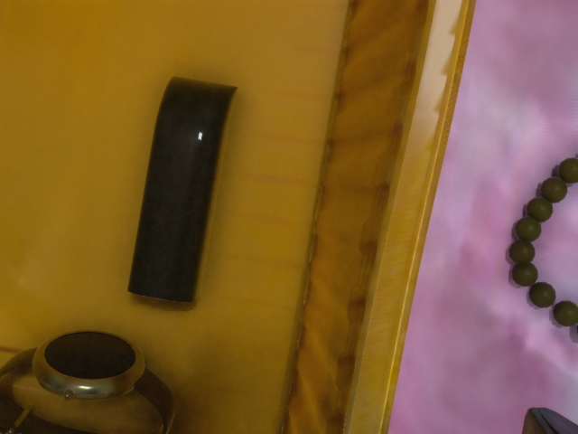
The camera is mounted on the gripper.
distance camera to the dark bead necklace near (534, 207): 9 in
distance camera to the point at (108, 376): 8 in
distance camera to the gold wristwatch near (105, 365): 8 in
distance camera to the point at (109, 355): 9 in
